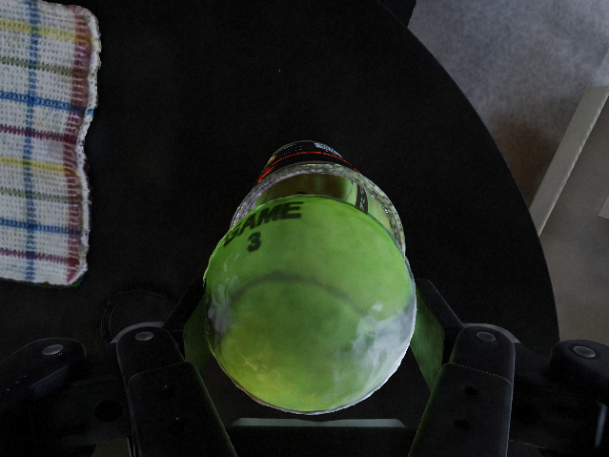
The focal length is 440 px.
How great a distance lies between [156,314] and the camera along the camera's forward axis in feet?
1.40

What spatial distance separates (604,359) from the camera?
92mm

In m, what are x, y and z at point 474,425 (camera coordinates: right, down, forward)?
(0.025, 0.029, 0.066)

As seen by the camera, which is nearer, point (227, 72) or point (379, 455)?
point (379, 455)

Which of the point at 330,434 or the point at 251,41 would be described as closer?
the point at 330,434

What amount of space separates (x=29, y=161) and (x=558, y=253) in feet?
3.48

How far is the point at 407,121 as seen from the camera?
38.6cm

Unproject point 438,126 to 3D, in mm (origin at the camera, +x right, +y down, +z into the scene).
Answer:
(119, -90, 388)

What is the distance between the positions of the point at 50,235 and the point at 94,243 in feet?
0.13

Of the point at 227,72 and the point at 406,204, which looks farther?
the point at 406,204

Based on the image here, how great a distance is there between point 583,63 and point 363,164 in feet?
3.34

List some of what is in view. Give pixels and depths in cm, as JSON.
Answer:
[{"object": "tennis ball", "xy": [308, 292], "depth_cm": 11.2}]

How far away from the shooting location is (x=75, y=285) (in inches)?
16.41

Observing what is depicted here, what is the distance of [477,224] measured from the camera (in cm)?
41.1

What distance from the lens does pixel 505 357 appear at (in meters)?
0.09

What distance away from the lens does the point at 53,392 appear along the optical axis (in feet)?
0.30

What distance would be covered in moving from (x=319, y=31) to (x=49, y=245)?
0.31m

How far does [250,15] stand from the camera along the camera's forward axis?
14.25 inches
